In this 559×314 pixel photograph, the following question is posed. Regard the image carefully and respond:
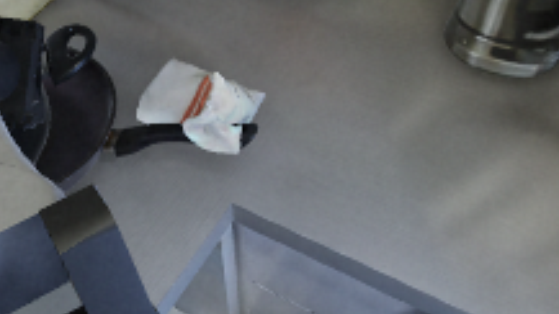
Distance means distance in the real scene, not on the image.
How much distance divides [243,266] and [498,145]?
392 mm

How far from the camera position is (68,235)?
0.797 ft

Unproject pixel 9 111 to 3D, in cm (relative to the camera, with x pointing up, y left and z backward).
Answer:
(4.0, 24.5, -52.8)

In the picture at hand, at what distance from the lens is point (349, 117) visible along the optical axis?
86.4 cm

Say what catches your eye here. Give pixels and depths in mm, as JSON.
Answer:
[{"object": "steel kettle", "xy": [498, 16], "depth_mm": 862}]

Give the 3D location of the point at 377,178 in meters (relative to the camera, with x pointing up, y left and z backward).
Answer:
(-0.025, -0.117, -0.796)

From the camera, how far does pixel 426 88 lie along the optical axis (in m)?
0.902

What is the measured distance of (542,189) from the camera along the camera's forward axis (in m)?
0.791

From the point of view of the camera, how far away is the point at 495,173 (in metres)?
0.804

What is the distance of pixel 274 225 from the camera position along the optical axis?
0.754 m

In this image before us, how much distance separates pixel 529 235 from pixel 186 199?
1.293ft

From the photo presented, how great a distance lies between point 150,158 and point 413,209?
335 millimetres

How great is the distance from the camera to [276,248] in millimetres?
853

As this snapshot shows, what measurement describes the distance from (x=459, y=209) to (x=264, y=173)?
0.768 feet

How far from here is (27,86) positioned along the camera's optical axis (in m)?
0.524
